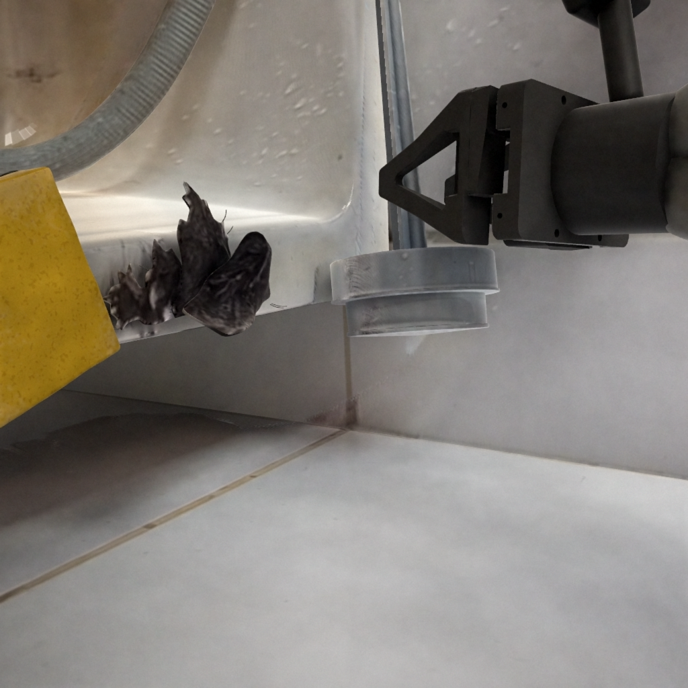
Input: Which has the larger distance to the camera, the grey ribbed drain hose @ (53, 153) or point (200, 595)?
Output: The grey ribbed drain hose @ (53, 153)
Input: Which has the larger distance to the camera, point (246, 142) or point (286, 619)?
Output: Point (246, 142)
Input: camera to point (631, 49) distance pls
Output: 11.5 inches
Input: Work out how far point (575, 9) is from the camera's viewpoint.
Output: 11.6 inches
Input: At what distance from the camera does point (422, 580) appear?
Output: 11.5 inches
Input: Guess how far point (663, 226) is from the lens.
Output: 11.1 inches
